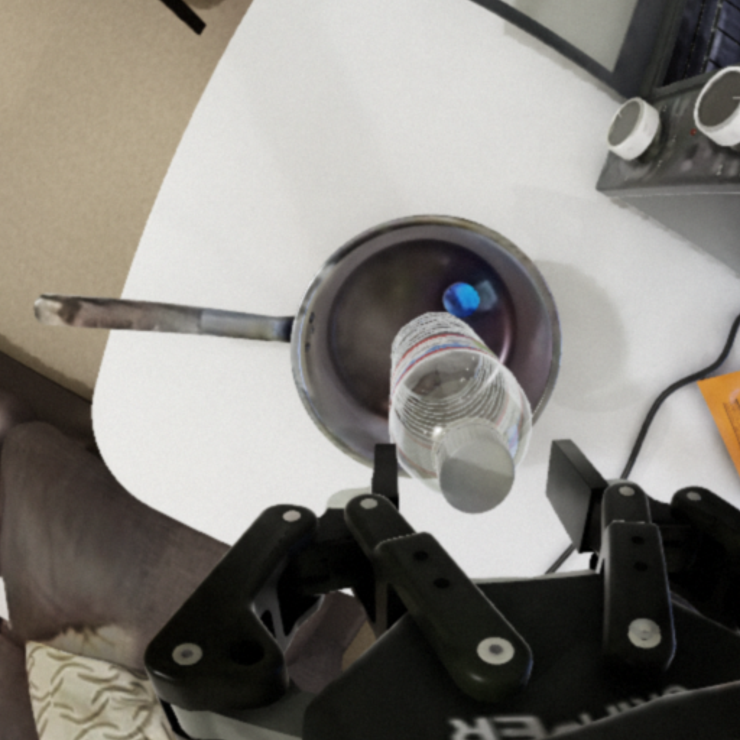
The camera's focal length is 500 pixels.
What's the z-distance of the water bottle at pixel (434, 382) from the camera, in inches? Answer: ~7.7 in
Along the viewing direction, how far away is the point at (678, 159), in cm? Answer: ~22.5 cm
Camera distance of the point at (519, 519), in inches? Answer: ~15.5 in
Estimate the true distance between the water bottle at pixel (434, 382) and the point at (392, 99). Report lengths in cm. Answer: ~23.1 cm
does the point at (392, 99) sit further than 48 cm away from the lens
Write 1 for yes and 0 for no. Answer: 0
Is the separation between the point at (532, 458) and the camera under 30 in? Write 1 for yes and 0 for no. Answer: 1
